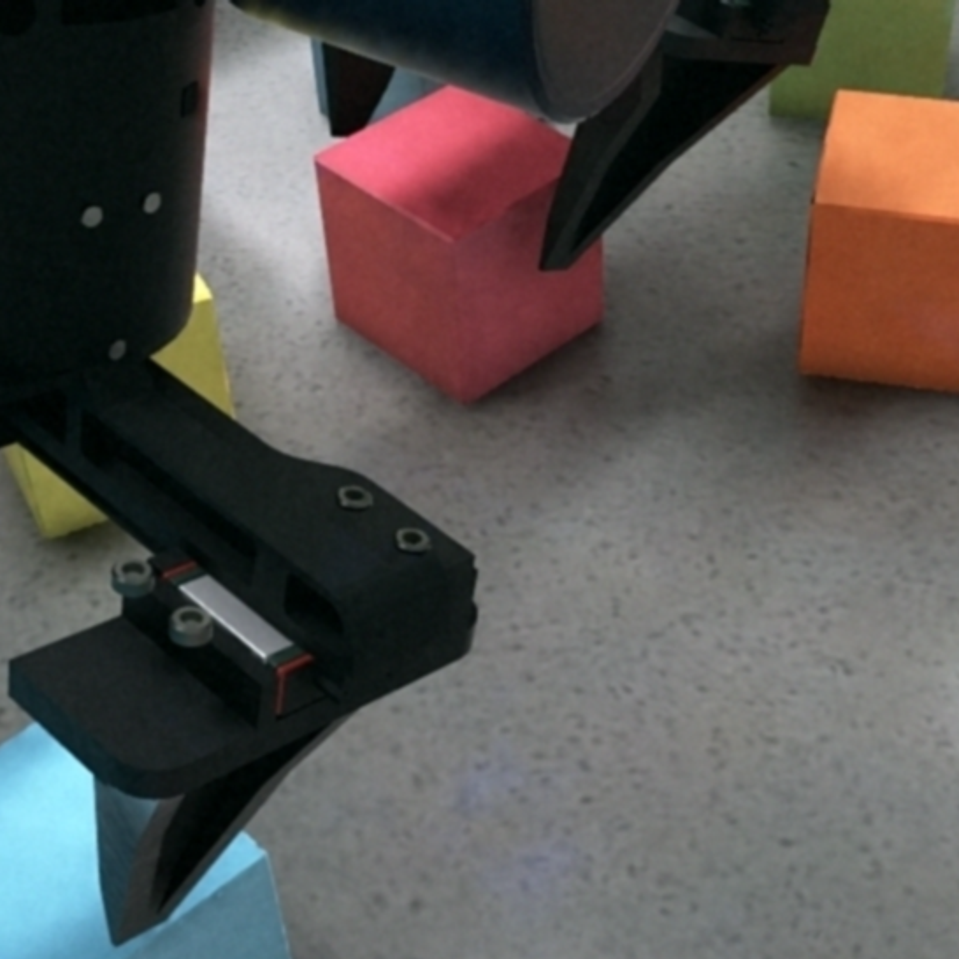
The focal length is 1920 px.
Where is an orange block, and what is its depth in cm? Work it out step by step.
Location: (908, 315)
Edge pixels: (905, 386), (933, 100)
Size in the image = sqrt((933 - 905)**2 + (386 - 100)**2) = 287 px
Real size ~ 7.9 cm
Distance = focal length * real size / size in the image = 1920 * 7.9 / 287 = 52.9 cm
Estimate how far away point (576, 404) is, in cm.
53.0
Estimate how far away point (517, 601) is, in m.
0.48
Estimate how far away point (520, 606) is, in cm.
47.6
